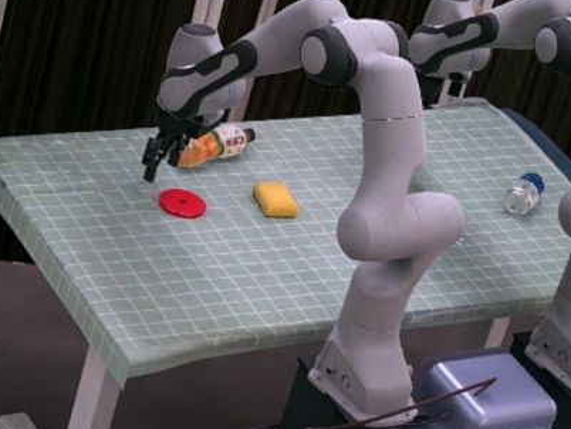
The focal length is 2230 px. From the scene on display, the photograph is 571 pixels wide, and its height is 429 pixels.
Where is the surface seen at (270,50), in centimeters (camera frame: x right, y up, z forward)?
(-2.7, 30.1, 409.6)

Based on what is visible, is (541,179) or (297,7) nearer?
(297,7)

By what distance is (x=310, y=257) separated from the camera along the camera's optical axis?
445.4 cm

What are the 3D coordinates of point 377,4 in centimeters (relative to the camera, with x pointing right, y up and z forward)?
(21.6, 49.4, 526.7)

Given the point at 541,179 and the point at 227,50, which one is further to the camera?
the point at 541,179

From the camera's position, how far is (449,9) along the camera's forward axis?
4.614 m

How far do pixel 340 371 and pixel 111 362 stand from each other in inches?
16.39

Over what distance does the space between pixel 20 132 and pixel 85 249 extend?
755mm

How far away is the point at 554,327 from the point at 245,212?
0.677 metres

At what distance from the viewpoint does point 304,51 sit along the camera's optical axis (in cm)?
394.9

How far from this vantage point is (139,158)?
461.3 centimetres

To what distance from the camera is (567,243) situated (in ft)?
15.640

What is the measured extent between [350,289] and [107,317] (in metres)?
0.452

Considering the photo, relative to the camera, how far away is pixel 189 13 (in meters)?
4.857

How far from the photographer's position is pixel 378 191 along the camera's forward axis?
390.5 centimetres

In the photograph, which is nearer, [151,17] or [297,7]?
[297,7]

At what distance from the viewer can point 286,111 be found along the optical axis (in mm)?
5489
